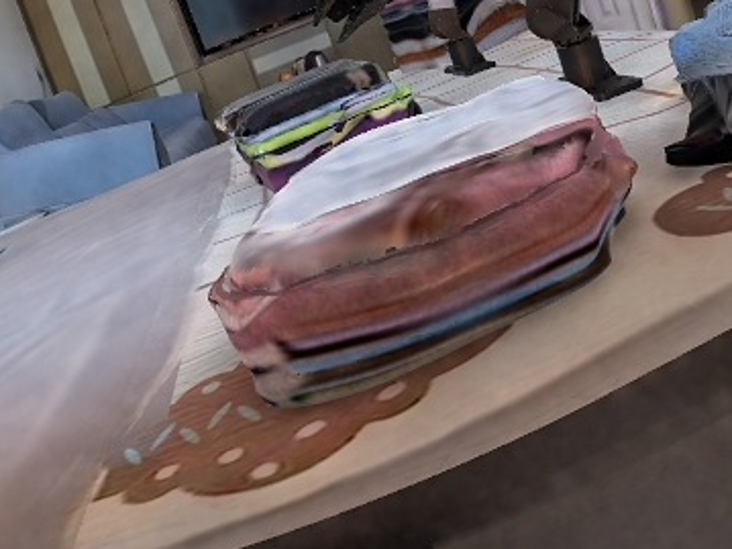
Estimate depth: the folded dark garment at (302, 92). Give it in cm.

Close to 99.9 cm.

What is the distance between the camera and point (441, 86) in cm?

It's about 146.1 cm away.

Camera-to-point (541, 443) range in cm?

It's 37.3 cm away.

